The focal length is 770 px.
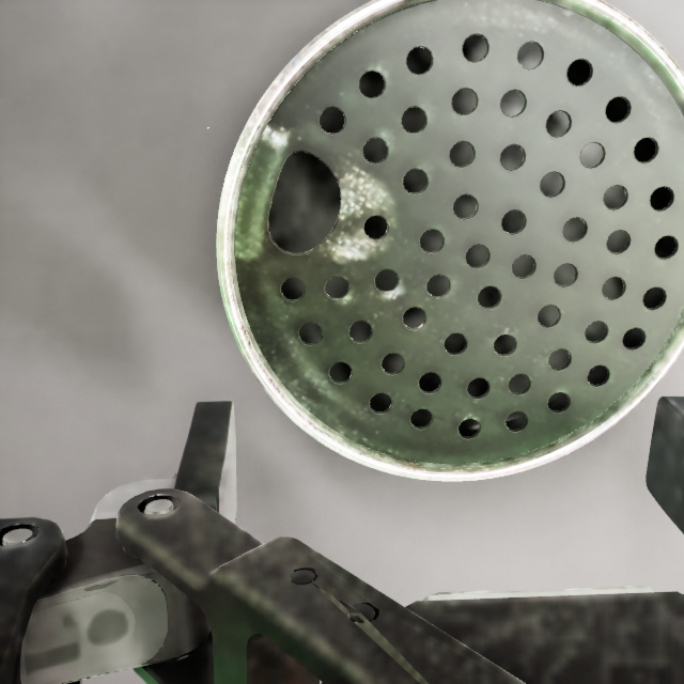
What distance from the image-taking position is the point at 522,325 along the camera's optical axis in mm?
142

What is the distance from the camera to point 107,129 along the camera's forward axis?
0.158 meters

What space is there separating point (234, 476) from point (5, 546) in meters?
0.055

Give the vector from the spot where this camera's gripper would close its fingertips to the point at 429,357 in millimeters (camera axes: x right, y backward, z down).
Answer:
(-4, 26, -13)

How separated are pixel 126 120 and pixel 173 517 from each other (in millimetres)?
90

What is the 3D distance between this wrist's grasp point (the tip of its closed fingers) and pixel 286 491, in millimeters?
45

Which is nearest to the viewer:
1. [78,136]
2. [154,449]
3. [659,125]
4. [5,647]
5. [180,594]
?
[5,647]

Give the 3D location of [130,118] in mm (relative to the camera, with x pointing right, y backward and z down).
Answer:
(-43, -158, -46)

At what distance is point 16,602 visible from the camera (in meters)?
0.089

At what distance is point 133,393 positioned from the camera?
178 mm

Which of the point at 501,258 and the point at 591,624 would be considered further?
the point at 501,258

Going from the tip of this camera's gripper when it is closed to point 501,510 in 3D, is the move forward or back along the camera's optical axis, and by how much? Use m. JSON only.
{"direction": "forward", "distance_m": 0.027}

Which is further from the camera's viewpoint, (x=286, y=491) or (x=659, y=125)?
(x=286, y=491)

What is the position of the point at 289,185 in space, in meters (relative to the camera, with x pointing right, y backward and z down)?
(-0.010, -0.144, -0.029)

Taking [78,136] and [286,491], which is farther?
[286,491]

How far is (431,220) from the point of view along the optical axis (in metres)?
0.134

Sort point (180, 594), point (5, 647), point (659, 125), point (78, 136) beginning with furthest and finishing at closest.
point (78, 136) → point (659, 125) → point (180, 594) → point (5, 647)

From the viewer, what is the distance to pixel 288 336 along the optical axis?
0.458 feet

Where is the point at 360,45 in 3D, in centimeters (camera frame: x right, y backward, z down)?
(0.3, -12.4, -4.8)

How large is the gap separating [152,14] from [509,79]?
0.072 metres

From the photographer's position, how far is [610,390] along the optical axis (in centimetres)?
14.8

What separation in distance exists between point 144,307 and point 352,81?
7.3 cm

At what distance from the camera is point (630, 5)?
0.158 meters

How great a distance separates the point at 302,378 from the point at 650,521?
0.112 m

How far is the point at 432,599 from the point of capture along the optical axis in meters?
0.096

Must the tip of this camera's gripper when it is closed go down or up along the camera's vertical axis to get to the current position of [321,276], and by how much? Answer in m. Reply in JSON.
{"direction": "up", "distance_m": 0.027}

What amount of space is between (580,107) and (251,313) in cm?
6.7
